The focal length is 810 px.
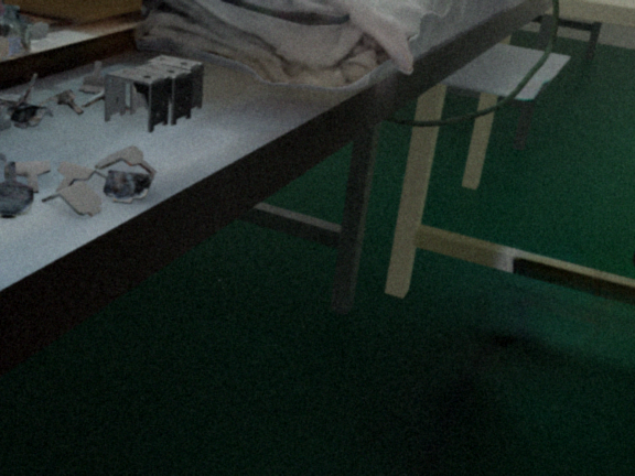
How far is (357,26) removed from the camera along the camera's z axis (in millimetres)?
677

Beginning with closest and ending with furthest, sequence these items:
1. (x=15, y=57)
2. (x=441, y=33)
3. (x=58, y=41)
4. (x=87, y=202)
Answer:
(x=87, y=202), (x=15, y=57), (x=58, y=41), (x=441, y=33)

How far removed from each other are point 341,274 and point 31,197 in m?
1.374

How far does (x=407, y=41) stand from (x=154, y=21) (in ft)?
0.712

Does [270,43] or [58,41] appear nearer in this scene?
[58,41]

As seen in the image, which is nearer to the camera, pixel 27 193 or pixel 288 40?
pixel 27 193

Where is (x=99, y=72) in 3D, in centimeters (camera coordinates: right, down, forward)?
(-15.7, -11.9, 57.3)

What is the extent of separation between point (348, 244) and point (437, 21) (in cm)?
94.7

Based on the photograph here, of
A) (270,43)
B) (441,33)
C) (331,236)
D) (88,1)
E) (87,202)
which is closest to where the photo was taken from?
(87,202)

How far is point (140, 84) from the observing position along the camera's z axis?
1.635 feet

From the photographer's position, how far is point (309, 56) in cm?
64.2

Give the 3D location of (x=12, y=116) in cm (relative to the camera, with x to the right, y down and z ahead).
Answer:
(-18.7, -7.5, 48.6)

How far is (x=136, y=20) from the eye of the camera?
27.59 inches

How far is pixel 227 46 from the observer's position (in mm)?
666

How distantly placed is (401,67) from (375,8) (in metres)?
0.056

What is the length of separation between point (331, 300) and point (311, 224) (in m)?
0.179

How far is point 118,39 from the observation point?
25.85 inches

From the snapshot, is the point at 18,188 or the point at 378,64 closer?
the point at 18,188

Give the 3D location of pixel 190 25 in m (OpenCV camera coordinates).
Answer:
(-0.109, -0.181, 0.684)

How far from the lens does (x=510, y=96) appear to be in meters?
0.913

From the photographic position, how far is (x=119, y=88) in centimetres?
51.3

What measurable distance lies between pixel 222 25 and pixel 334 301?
115.2 cm

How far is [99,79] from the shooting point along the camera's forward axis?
0.573m
